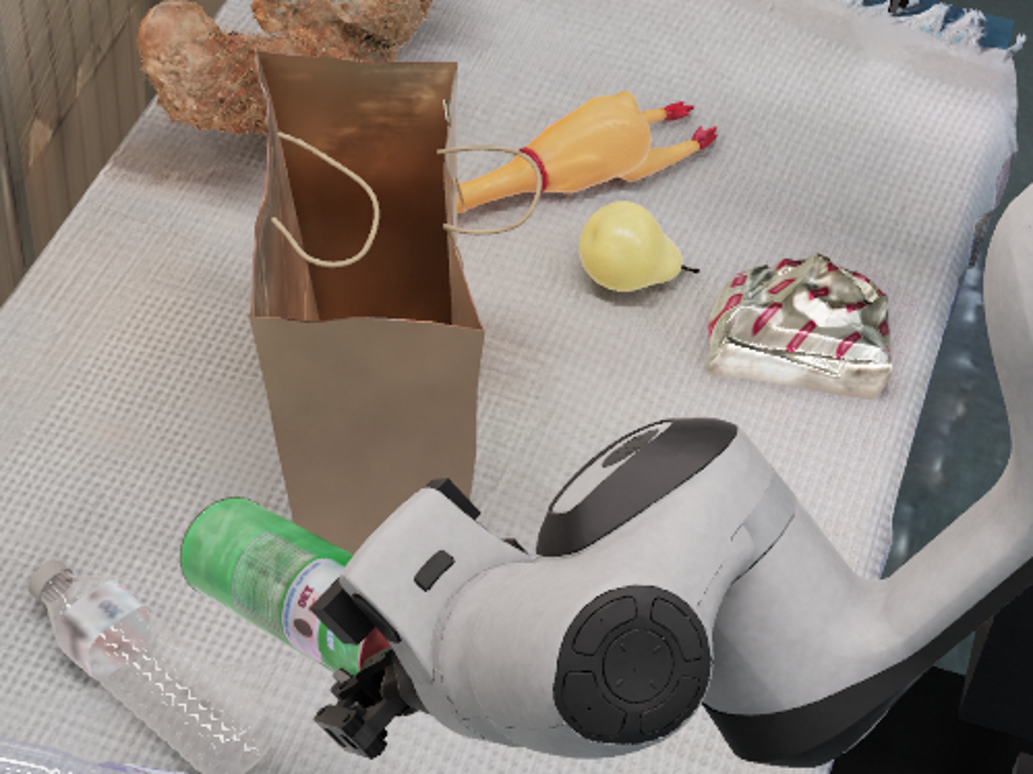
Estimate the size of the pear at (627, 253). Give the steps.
Real size ≈ 7.5 cm
Opposite edges: (594, 214), (653, 283)
Size in pixels = √((653 - 594)² + (283 - 214)²) = 91 px
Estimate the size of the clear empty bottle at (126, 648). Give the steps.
Real size ≈ 19.7 cm
Opposite edges: (49, 580), (256, 762)
Size in pixels = √((256 - 49)² + (762 - 580)²) = 276 px
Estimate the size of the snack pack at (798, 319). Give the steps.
Real size ≈ 15.1 cm
Opposite edges: (714, 305), (889, 334)
Size in pixels = √((889 - 714)² + (334 - 305)²) = 177 px
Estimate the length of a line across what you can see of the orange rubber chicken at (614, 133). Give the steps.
Real size ≈ 8.1 cm
Opposite edges: (598, 97), (635, 180)
Size in pixels = √((635 - 598)² + (180 - 97)²) = 91 px
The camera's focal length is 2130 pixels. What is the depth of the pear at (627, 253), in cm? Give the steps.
Distance from the camera = focal length · real size / size in pixels = 2130 · 7.5 / 91 = 175.5 cm
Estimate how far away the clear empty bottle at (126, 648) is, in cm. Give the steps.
Distance from the camera = focal length · real size / size in pixels = 2130 · 19.7 / 276 = 152.0 cm
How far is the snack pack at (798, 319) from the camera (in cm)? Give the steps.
Distance from the camera = focal length · real size / size in pixels = 2130 · 15.1 / 177 = 181.7 cm
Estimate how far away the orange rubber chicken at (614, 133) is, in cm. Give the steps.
Distance from the camera = focal length · real size / size in pixels = 2130 · 8.1 / 91 = 189.6 cm
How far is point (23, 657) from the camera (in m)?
1.461
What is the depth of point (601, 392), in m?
1.710
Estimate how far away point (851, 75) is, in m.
2.042
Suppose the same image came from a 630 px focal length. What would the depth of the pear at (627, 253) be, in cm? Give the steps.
Distance from the camera = focal length · real size / size in pixels = 630 · 7.5 / 91 = 51.9 cm
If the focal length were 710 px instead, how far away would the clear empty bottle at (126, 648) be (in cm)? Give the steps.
Distance from the camera = focal length · real size / size in pixels = 710 · 19.7 / 276 = 50.7 cm
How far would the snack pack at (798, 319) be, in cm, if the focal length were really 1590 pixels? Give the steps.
Distance from the camera = focal length · real size / size in pixels = 1590 · 15.1 / 177 = 135.6 cm
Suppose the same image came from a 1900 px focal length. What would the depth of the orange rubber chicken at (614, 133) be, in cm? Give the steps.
Distance from the camera = focal length · real size / size in pixels = 1900 · 8.1 / 91 = 169.1 cm
